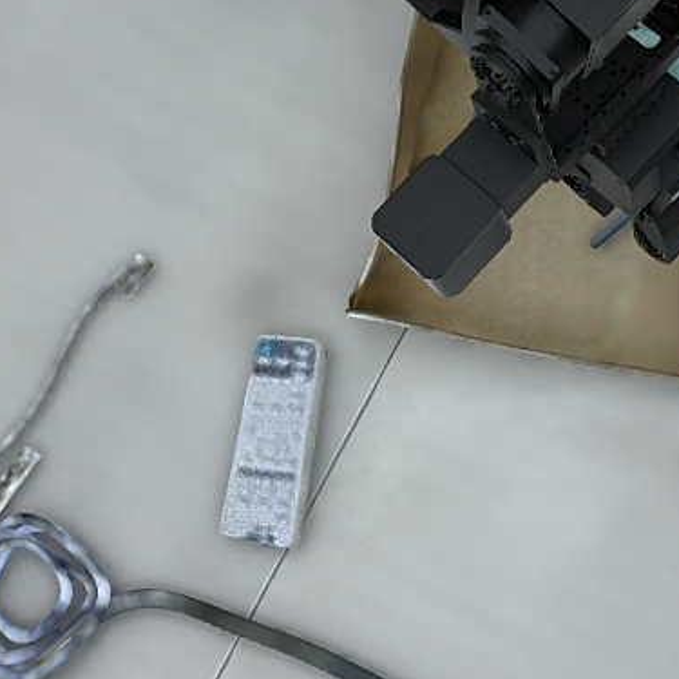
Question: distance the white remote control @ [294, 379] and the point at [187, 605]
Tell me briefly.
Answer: 17 cm or so.

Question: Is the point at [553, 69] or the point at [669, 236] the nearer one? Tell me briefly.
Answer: The point at [553, 69] is closest.

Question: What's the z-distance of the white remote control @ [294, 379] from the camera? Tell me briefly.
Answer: Its depth is about 86 cm.

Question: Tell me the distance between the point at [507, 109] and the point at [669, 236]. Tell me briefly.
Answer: They're about 17 cm apart.

